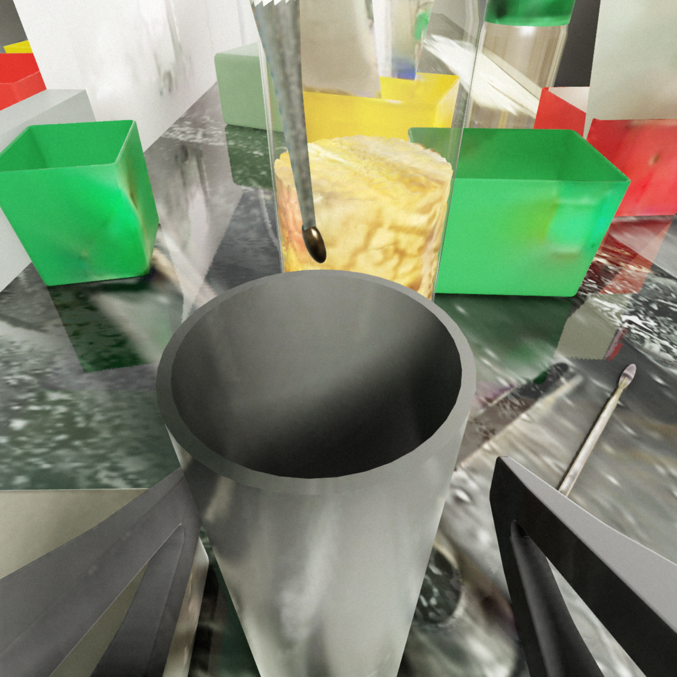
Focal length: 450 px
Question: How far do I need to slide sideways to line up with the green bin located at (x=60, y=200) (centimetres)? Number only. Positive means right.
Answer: -19.5

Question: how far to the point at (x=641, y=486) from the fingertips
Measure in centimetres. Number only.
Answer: 18.0

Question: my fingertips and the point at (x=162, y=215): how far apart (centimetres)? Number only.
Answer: 39.8

